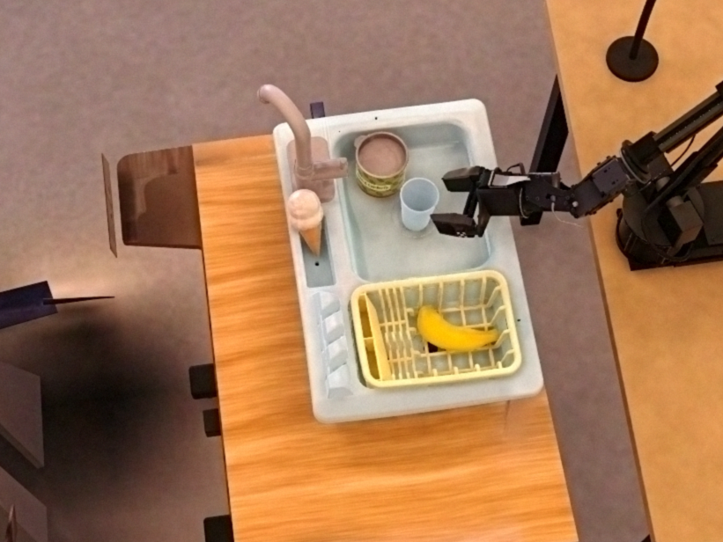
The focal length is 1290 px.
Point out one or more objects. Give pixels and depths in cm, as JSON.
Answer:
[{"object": "yellow dish rack", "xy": [372, 356], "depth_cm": 153.6}, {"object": "toy faucet spout", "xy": [298, 128], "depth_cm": 145.0}, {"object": "yellow banana", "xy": [465, 340], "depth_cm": 153.0}, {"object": "light blue cup", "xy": [421, 191], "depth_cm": 160.4}, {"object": "ice cream cone", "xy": [309, 203], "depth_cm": 152.5}]

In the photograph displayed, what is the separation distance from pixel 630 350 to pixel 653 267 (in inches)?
4.67

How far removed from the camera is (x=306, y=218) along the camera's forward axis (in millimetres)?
1532

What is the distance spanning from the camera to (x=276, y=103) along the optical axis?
1.45m

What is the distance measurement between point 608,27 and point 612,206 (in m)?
0.28

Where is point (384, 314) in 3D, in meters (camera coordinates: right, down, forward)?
(0.028, 0.052, 1.554)

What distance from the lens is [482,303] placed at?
1.58m

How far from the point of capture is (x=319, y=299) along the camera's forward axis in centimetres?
151.1

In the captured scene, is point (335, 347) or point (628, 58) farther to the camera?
point (628, 58)

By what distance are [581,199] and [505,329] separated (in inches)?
7.34

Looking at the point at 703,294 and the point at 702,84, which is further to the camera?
the point at 702,84

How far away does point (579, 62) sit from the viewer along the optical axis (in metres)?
1.80

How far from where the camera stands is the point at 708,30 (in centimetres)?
182.0

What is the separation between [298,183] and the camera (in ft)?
5.09

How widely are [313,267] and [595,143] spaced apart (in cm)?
44.0

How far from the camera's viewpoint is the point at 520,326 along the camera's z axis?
1.52 m

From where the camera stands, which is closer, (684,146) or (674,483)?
(674,483)

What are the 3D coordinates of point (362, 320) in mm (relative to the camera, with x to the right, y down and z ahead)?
(1, 60, 1554)
